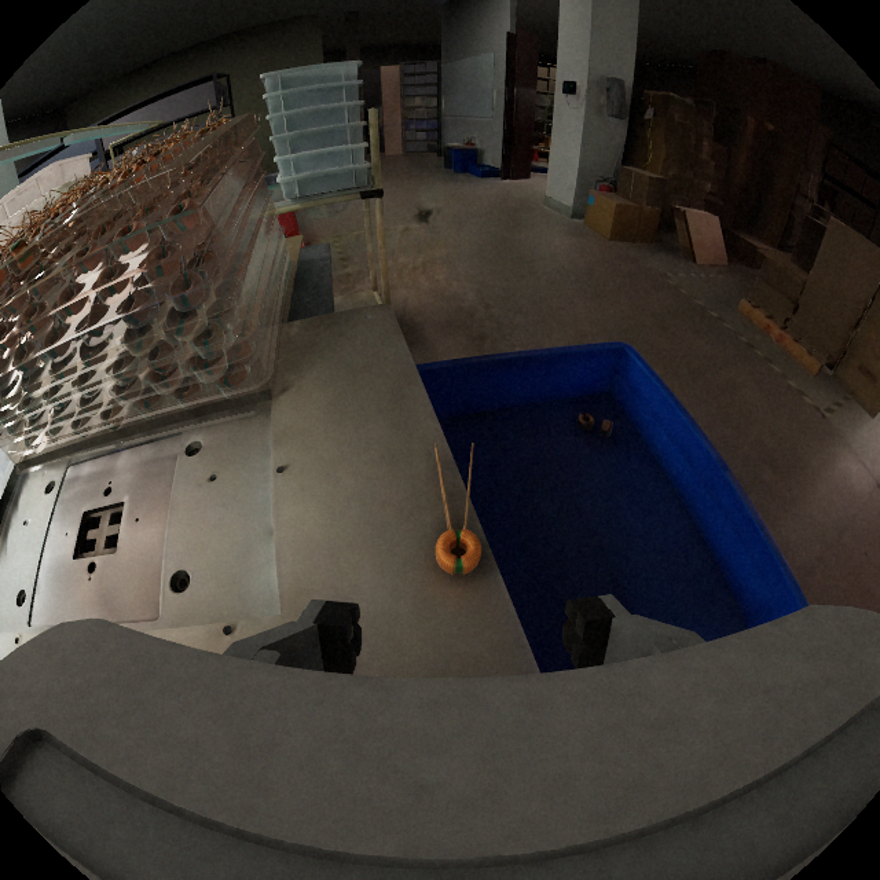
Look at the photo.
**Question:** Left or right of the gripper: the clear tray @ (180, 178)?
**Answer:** left

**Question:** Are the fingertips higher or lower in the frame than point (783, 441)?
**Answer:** lower

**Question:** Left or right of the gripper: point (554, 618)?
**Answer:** right

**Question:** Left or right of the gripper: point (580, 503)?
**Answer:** right

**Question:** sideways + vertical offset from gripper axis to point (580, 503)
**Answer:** right 0.140 m, down 0.028 m

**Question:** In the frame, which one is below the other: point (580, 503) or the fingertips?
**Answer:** the fingertips

